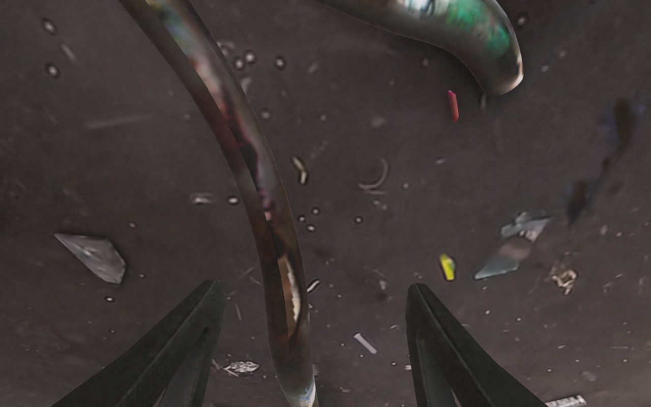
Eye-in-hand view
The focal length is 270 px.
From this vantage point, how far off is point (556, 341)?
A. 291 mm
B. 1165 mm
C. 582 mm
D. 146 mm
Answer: A
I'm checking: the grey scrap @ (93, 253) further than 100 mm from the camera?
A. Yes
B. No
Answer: A
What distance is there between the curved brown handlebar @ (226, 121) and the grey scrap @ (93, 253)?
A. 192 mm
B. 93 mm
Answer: A
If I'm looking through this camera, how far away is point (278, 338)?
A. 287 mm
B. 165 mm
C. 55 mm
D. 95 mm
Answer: B
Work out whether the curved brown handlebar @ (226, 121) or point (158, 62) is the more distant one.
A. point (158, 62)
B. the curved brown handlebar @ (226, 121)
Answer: A
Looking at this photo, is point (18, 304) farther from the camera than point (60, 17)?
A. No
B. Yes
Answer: B
